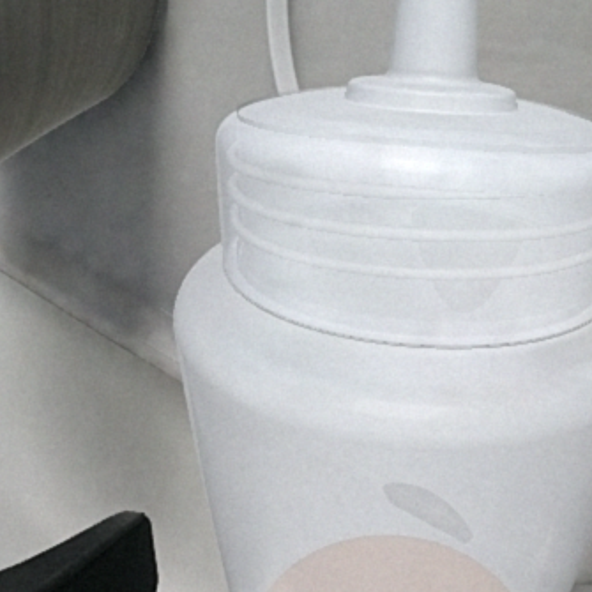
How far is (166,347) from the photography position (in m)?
0.161

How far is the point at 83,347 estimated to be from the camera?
0.647 feet

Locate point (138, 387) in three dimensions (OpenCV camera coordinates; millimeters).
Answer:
(-52, 29, 195)

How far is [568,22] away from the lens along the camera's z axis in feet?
0.281

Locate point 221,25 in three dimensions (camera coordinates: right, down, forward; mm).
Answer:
(-16, -54, 114)

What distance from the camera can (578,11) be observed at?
0.084 meters

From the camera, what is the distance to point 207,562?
243mm

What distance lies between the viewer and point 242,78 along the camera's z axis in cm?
11.8

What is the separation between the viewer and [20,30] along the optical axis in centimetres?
8.3

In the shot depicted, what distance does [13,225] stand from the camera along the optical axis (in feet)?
0.567

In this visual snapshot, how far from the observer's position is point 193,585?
264 mm
